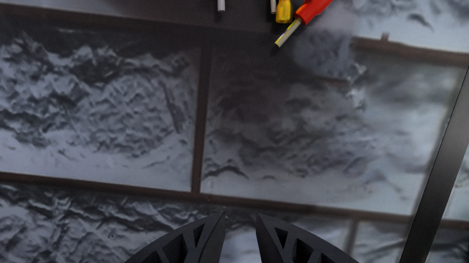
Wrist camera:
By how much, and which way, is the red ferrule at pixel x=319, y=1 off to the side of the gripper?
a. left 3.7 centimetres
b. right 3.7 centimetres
b. right 3.7 centimetres

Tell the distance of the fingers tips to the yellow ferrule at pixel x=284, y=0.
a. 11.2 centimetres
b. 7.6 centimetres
a. 11.2 centimetres

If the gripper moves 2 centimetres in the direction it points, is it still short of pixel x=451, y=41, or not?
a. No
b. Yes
b. Yes

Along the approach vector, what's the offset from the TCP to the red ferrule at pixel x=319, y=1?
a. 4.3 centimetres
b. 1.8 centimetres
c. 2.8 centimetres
c. 2.8 centimetres

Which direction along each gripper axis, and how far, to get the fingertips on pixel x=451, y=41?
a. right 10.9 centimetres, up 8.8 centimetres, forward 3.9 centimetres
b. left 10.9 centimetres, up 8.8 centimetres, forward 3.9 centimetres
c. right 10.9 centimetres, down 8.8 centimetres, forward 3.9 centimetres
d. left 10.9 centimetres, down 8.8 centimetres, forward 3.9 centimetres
a. right 10.9 centimetres, up 8.8 centimetres, forward 3.9 centimetres

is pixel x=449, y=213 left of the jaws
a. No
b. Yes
a. No

